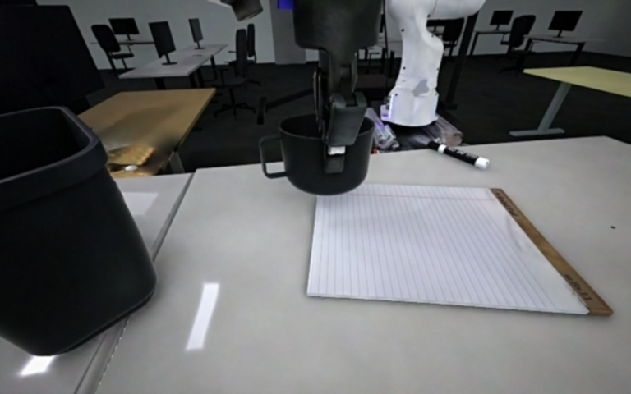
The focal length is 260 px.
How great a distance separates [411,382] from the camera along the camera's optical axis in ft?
0.687

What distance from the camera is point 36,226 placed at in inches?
6.67

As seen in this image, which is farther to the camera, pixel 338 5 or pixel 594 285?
pixel 594 285

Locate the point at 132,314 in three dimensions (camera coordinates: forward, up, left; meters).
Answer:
(0.263, -0.119, 0.185)

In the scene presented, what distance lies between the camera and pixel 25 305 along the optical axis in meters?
0.183

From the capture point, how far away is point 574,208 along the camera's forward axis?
0.390 meters

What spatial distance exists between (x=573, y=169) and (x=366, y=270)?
47.8cm

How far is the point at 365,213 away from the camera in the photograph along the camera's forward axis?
0.375m

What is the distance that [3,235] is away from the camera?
0.524 feet

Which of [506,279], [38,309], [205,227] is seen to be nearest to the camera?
[38,309]

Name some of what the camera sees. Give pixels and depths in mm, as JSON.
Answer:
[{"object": "white notepad", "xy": [481, 251], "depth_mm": 314}]

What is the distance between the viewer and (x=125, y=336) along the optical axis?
0.245 meters

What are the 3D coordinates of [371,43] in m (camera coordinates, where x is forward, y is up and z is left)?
(0.218, 0.129, -0.047)

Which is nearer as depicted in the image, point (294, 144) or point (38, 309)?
point (38, 309)

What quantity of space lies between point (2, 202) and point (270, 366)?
0.704ft

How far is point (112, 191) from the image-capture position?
0.205 meters

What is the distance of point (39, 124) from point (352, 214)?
0.373m

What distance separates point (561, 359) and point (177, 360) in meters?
0.332
